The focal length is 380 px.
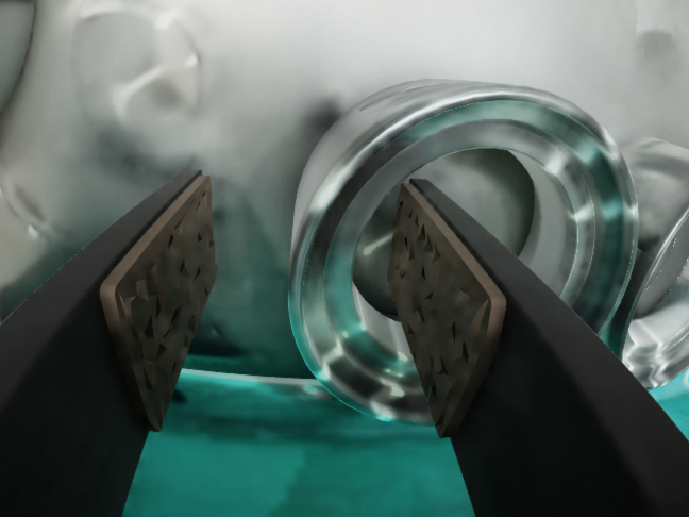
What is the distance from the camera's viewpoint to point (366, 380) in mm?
78

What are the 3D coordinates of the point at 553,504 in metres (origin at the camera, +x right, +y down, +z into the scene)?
(0.019, 0.022, 0.026)

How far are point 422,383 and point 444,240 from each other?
0.023 meters

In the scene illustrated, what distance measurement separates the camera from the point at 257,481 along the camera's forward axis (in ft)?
0.281

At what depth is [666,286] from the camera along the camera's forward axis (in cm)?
11.3

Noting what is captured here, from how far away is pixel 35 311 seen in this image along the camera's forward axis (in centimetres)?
2.8

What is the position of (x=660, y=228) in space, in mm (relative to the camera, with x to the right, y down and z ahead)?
(74, -6, 67)

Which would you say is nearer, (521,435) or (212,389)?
(521,435)

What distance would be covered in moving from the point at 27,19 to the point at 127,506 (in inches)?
4.98

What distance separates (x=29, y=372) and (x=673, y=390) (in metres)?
0.202

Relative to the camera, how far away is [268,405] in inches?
3.90

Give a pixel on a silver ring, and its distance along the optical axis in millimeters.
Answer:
(586, 274), 77 millimeters

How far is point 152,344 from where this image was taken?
0.045 meters

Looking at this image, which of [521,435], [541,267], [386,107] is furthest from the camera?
[541,267]

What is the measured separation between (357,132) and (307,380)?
0.072 m

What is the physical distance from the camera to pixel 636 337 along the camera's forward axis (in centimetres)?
9.9

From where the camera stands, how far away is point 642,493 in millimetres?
17

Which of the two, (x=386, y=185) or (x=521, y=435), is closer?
(x=521, y=435)
